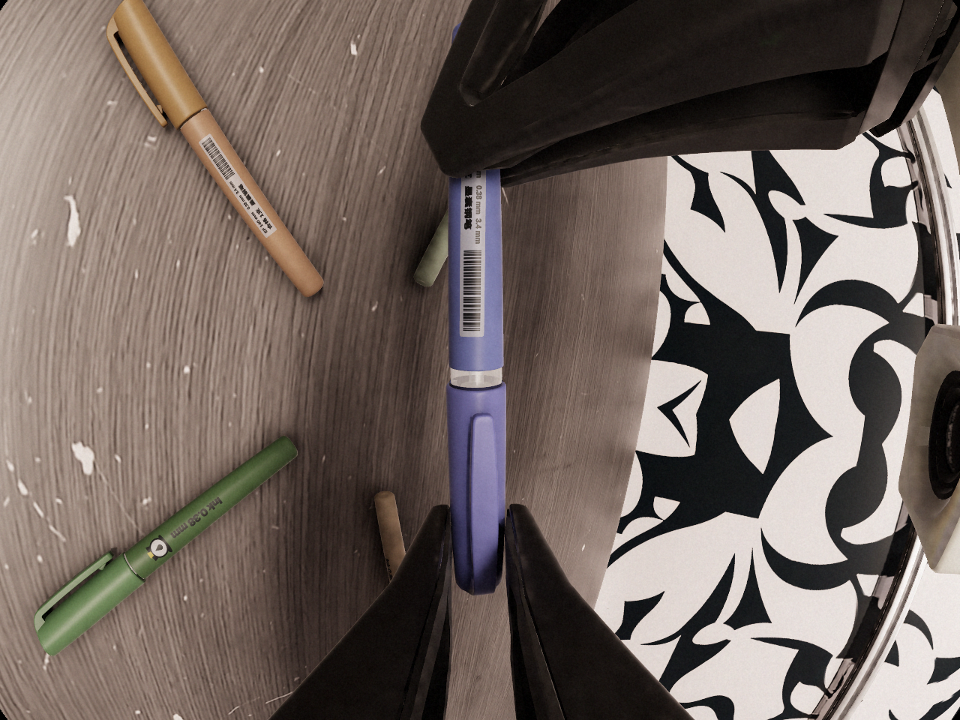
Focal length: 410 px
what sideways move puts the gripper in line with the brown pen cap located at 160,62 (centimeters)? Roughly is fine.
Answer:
10 centimeters left.
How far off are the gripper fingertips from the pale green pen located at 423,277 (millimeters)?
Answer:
117 millimeters.
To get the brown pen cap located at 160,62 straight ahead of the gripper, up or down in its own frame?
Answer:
Up.
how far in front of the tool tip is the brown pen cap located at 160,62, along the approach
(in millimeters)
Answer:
48 millimeters.
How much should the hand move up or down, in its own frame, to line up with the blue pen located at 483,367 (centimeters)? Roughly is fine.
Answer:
4 centimeters up.
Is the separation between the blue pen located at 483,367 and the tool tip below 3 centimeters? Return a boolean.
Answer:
False
